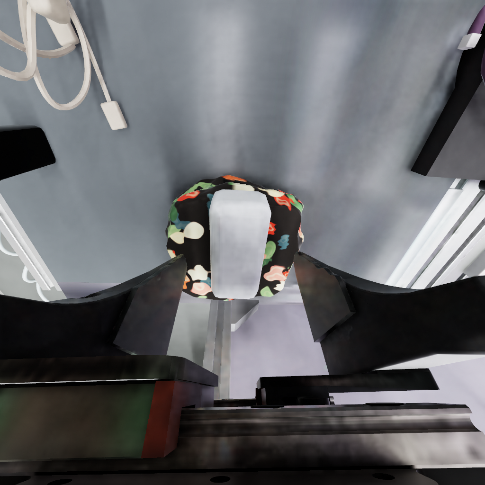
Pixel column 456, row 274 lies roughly 0.37 m from the fingertips.
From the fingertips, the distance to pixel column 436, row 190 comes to 0.22 m.
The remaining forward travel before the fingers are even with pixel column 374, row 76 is 0.11 m.
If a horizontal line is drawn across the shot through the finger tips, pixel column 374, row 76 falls above it.
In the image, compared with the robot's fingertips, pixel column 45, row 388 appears lower.
